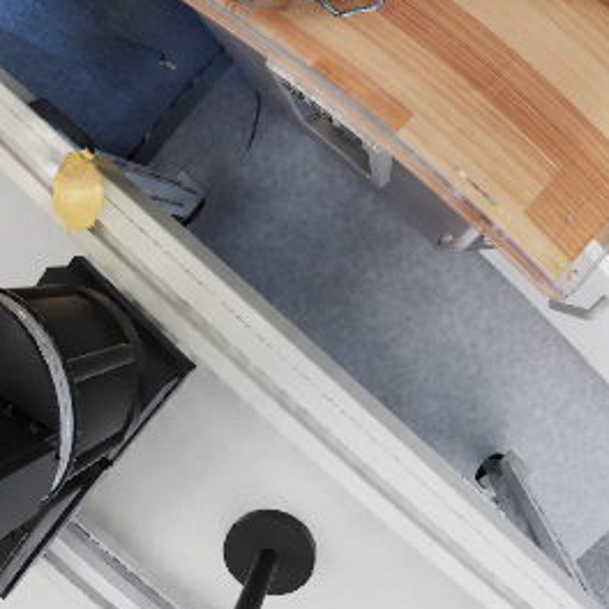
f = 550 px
**Question:** I need the depth offset of the point at (x=84, y=596) relative to the point at (x=130, y=411), please.
(A) 107 mm
(B) 62 mm
(C) 36 mm
**Answer:** B

**Question:** How much distance lies between the point at (x=211, y=321) and the point at (x=335, y=444), point to point?
(A) 171 mm
(B) 592 mm
(C) 318 mm
(D) 92 mm
**Answer:** D

**Question:** Say which is more distant from the camera: the point at (x=224, y=474) or the point at (x=335, y=444).
(A) the point at (x=224, y=474)
(B) the point at (x=335, y=444)
**Answer:** A

**Question:** Distance, the point at (x=74, y=88) to the point at (x=130, y=411)?
(A) 478 mm
(B) 56 mm
(C) 234 mm
(D) 115 mm
**Answer:** A

**Question:** Q: distance between the point at (x=349, y=402) and the point at (x=224, y=474)?
(A) 107 mm
(B) 158 mm
(C) 73 mm
**Answer:** A

